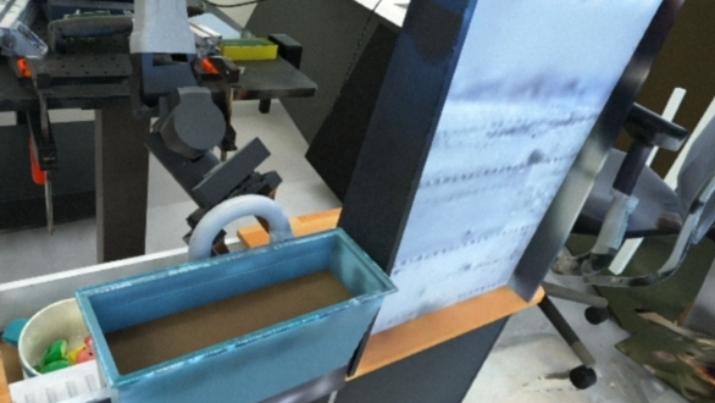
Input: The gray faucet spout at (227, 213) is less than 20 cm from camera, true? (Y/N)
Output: N
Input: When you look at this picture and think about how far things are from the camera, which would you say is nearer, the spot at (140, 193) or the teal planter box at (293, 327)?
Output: The teal planter box at (293, 327)
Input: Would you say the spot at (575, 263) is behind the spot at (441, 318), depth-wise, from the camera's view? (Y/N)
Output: Y
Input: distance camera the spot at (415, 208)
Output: 58.3 cm
